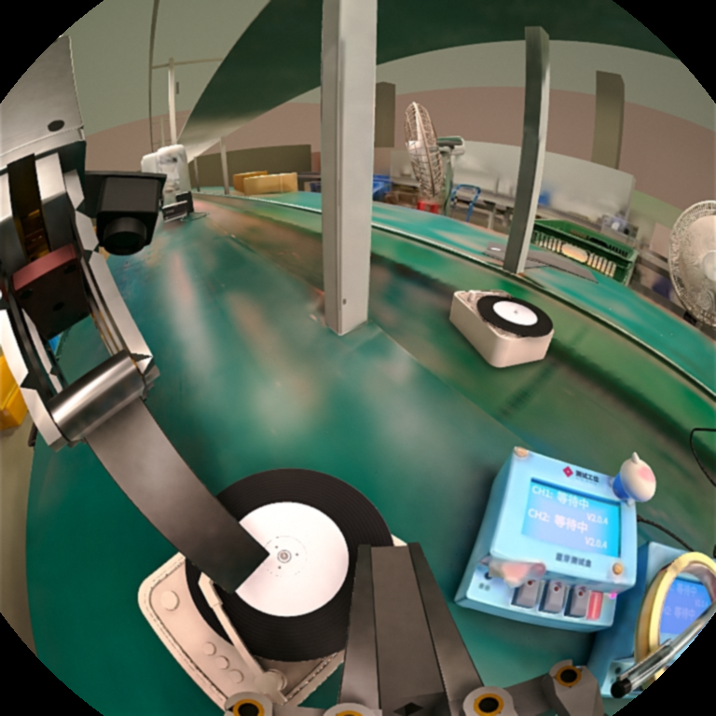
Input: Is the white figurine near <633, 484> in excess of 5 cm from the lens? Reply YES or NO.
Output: YES
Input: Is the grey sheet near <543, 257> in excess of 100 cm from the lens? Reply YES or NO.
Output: NO
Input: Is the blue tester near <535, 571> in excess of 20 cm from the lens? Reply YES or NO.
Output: NO
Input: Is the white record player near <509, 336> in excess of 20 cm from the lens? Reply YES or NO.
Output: YES
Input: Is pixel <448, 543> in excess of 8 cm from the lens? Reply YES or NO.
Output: YES
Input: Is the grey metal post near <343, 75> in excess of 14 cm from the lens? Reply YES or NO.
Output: YES
